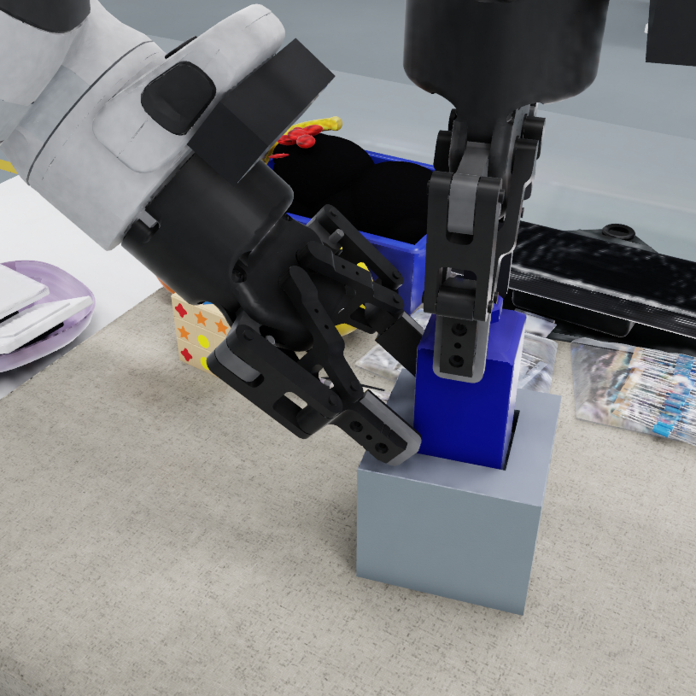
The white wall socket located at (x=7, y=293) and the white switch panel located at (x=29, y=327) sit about 7.3 centimeters from each other.
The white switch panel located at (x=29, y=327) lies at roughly 69.6 centimeters from the camera.
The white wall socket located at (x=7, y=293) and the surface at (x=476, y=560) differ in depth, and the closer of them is the surface at (x=476, y=560).
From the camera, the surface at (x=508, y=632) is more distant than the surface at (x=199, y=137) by 8.9 centimeters.
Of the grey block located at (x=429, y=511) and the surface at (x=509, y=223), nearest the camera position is the surface at (x=509, y=223).
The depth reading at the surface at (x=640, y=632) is 44.8 centimeters.
